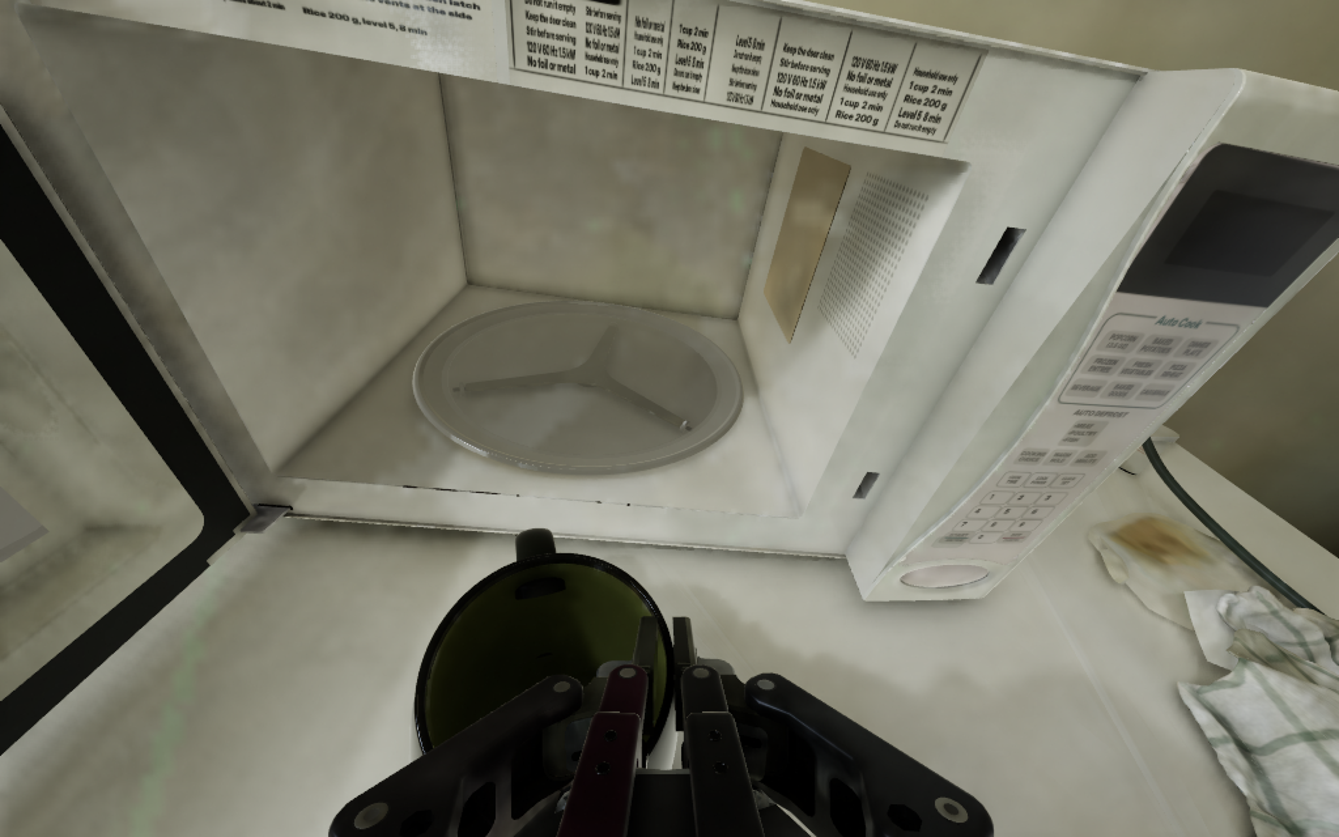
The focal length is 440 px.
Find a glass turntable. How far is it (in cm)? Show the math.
Position in the image: (548, 382)
Endpoints: (413, 387), (744, 387)
Size in the image = 744 - 413 = 331 px
Actual size ≈ 29.0 cm
Depth = focal length * actual size / size in the image = 440 * 29.0 / 331 = 38.5 cm
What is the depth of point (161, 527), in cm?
22.6
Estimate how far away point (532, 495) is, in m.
0.291
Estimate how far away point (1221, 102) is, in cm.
13.5
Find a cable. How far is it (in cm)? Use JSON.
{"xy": [1250, 560], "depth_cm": 38.6}
